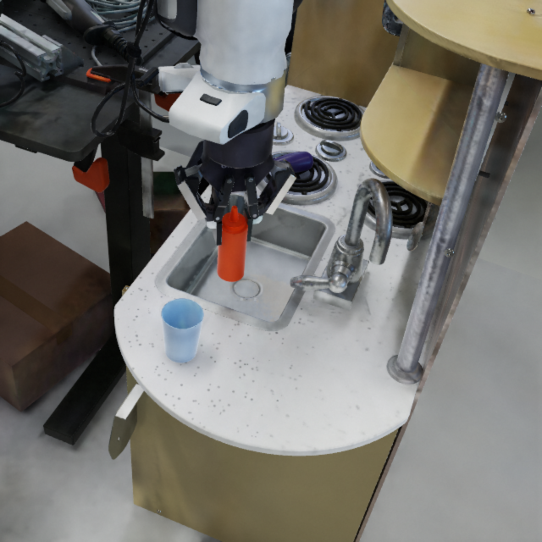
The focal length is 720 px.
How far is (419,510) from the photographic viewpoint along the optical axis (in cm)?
137.0

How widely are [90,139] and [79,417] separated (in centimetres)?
65.4

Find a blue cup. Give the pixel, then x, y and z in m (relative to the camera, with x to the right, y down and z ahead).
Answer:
(185,325), at (-0.102, 0.065, 0.861)

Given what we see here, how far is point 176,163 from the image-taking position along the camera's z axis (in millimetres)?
2099

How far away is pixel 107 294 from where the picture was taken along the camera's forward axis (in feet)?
4.886

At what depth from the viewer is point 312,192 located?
111.4 centimetres

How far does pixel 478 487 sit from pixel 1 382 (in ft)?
3.138

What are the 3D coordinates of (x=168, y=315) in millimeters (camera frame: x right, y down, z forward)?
(-120, 52, 839)

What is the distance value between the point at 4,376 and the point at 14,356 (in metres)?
0.058

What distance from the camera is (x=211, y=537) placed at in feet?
4.213

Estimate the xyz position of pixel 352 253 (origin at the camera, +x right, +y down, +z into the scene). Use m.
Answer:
(0.105, -0.022, 0.923)

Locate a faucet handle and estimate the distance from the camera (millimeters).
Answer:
(334, 283), 908 millimeters

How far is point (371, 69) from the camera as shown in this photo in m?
1.288

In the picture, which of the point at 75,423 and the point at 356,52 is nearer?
the point at 356,52

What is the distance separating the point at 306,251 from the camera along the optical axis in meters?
1.108

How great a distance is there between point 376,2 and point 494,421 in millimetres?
893

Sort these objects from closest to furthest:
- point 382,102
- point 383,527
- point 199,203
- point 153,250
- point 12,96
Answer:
1. point 199,203
2. point 382,102
3. point 12,96
4. point 383,527
5. point 153,250

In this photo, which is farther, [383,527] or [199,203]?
[383,527]

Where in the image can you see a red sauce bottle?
[229,268]

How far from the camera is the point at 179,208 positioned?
5.671 feet
